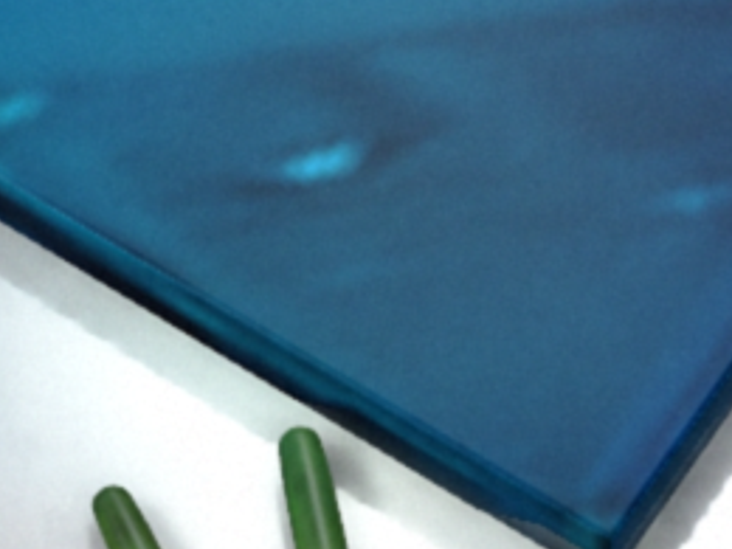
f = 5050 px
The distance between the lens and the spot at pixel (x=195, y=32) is 2.36 m.
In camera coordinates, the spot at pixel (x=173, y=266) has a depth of 2.29 m.
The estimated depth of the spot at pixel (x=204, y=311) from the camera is 2.28 m.
